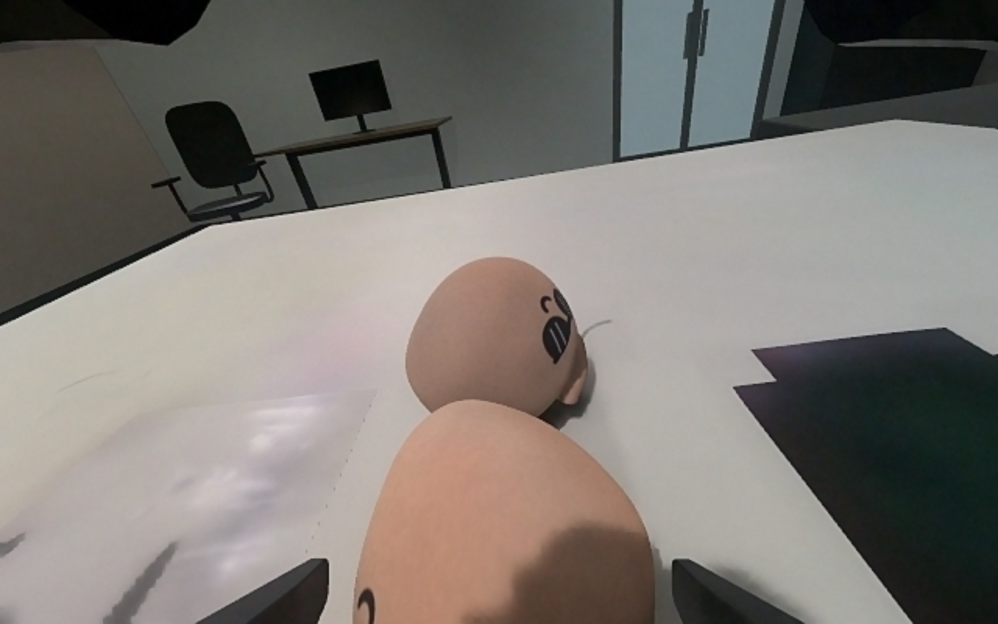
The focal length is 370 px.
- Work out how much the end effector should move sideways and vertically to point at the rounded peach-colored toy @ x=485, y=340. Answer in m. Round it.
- 0.01 m to the left and 0.06 m up.
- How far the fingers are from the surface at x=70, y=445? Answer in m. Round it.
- Approximately 0.31 m.
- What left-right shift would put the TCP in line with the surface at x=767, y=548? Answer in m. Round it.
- Around 0.09 m to the right.
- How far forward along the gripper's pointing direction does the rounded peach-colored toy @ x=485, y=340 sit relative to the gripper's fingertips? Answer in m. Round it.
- 0.06 m forward.
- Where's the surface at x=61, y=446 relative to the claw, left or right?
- Left, that's it.
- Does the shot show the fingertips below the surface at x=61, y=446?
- Yes.
